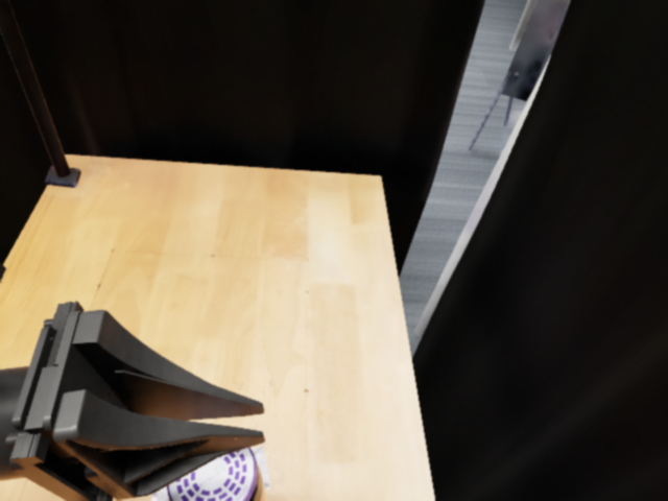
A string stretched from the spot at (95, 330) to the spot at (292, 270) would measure 52 centimeters.
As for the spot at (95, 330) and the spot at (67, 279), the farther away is the spot at (67, 279).
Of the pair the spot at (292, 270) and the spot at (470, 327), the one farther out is the spot at (470, 327).
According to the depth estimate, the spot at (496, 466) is 93 centimeters from the camera.
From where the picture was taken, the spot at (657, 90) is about 57 centimeters away.
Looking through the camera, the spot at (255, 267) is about 74 centimeters away.
